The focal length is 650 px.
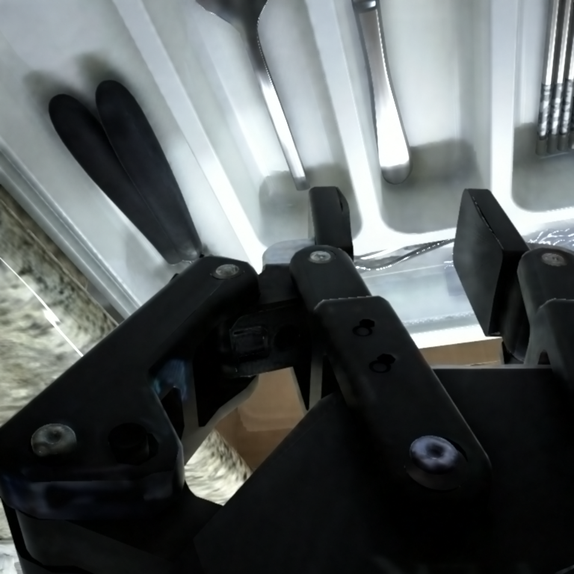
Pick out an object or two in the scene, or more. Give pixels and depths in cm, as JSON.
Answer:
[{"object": "steel chopstick", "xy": [564, 44], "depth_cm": 28.4}, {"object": "teaspoon", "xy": [247, 13], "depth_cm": 27.0}, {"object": "table knife", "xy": [375, 44], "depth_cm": 28.2}, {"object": "small fork", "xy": [403, 258], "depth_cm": 41.0}, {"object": "black handled utensil", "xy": [110, 146], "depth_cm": 32.0}]

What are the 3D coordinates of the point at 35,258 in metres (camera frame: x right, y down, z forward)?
(-0.103, -0.012, 0.267)

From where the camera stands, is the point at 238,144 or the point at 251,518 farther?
the point at 238,144

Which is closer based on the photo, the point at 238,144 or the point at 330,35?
the point at 330,35

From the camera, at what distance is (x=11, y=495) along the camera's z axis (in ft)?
0.267

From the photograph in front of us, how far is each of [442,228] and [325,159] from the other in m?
0.073

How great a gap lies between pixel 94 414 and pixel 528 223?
0.996ft

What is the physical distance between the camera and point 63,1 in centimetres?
26.9

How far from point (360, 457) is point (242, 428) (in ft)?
1.694

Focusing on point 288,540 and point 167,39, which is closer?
point 288,540

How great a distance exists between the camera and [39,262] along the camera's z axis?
26.9 centimetres

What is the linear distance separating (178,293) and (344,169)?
25.0cm

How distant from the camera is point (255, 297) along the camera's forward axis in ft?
0.394

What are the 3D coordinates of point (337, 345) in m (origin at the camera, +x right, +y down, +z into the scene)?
(0.007, 0.008, 0.094)

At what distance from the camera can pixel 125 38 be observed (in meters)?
0.283

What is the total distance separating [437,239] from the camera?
354mm

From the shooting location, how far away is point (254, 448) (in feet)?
1.878

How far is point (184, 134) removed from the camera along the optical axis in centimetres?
28.7
